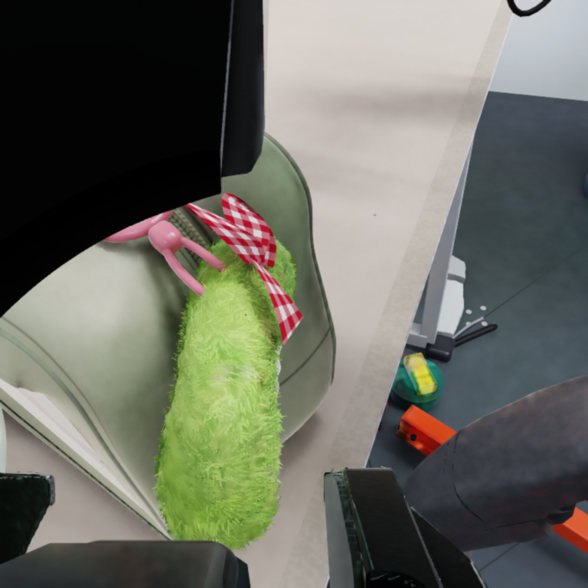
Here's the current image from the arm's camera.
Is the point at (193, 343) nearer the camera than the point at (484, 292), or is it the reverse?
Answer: The point at (193, 343) sits closer.
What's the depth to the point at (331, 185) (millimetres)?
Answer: Approximately 400 mm.
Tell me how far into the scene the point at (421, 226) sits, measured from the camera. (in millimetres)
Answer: Depth: 360 mm.
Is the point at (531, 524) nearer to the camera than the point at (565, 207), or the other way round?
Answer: The point at (531, 524) is closest.
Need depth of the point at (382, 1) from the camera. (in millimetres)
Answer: Roughly 657 mm from the viewpoint.
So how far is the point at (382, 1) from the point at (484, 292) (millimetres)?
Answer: Looks like 864 mm.
